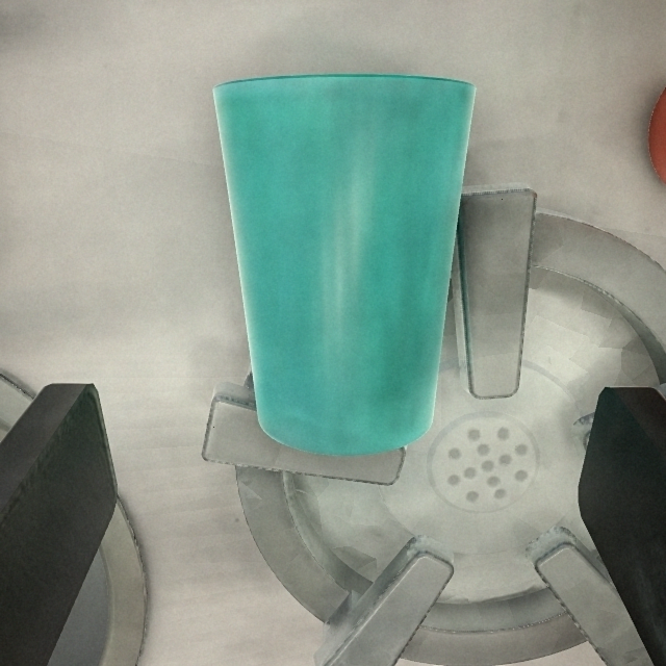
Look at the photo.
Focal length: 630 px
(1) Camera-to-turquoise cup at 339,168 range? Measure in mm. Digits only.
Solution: 100
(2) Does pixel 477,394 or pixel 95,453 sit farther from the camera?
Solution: pixel 477,394
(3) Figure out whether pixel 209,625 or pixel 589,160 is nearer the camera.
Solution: pixel 589,160
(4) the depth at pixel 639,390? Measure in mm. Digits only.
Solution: 79
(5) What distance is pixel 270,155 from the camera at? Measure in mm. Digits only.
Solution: 103
